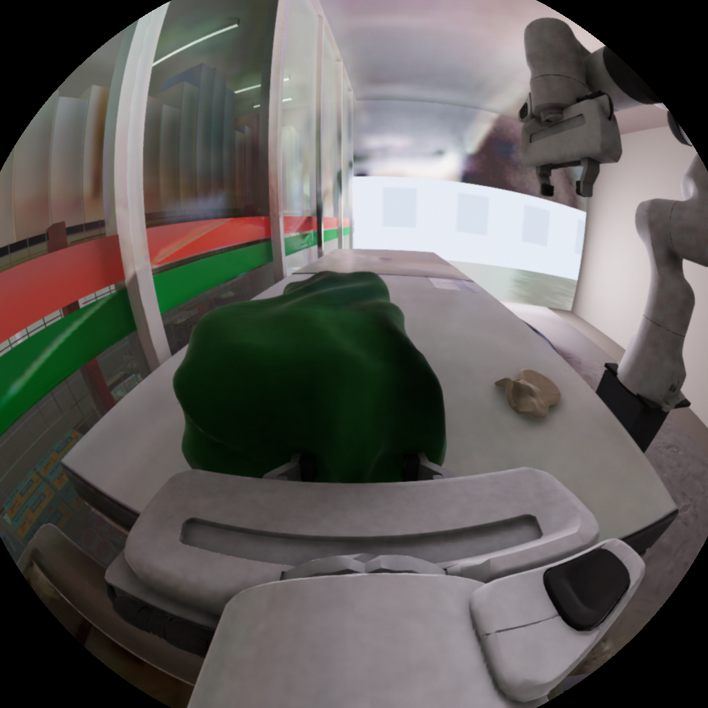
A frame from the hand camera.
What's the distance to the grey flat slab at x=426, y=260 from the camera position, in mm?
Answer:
about 1601 millimeters
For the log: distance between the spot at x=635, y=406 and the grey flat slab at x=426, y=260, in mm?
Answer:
about 1458 millimeters
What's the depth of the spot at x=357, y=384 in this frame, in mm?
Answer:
about 146 millimeters
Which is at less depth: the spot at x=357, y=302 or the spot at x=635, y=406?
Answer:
the spot at x=357, y=302
